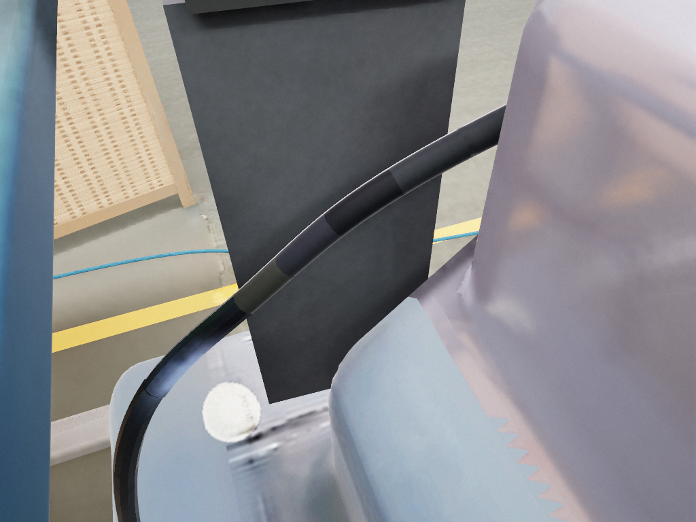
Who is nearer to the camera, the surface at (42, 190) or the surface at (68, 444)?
The surface at (42, 190).
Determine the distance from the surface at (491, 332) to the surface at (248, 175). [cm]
Around 15.3 centimetres.
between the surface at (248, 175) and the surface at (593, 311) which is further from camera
The surface at (248, 175).
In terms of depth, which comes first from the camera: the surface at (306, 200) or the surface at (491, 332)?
The surface at (491, 332).
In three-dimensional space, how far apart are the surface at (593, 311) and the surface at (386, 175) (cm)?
Around 11.1 centimetres.
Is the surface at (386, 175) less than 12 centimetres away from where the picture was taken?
No.
